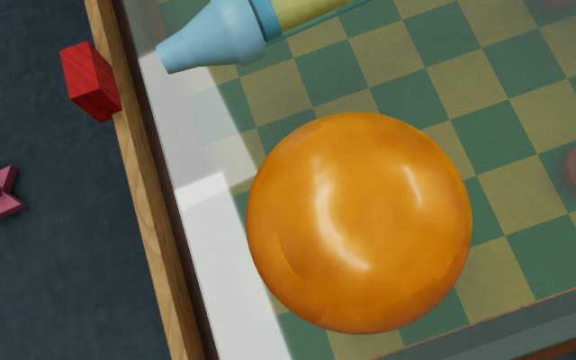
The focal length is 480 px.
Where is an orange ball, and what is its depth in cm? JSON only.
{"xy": [338, 235], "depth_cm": 14.0}
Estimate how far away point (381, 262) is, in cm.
13.8
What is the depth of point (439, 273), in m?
0.145
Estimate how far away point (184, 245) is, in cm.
20.4
